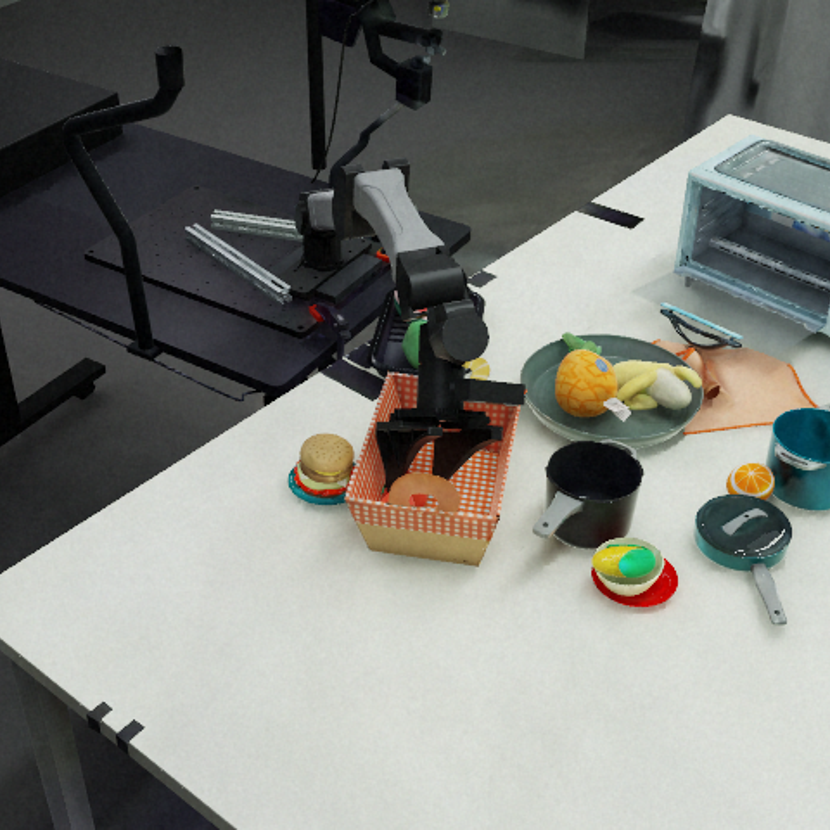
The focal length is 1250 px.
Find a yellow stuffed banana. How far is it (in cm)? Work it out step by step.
Pixel: (632, 381)
Edge pixels: (657, 363), (657, 407)
Size in pixels = 407 - 363 = 44 px
Actual size ≈ 6.1 cm
Distance from the camera = focal length * actual size / size in pixels = 1250 * 6.1 / 44 = 173.3 cm
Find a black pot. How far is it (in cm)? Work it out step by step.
Pixel: (585, 472)
Edge pixels: (576, 548), (602, 441)
Size in pixels = sqrt((602 - 576)^2 + (548 - 441)^2) = 110 px
Actual size ≈ 14.0 cm
Distance from the camera = focal length * actual size / size in pixels = 1250 * 14.0 / 110 = 159.1 cm
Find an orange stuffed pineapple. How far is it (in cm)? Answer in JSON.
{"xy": [576, 393], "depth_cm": 167.1}
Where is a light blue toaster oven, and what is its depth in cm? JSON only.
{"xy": [747, 274], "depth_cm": 194.5}
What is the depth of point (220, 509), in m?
1.576
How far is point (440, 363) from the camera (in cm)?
149.1
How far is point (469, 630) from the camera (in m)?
1.409
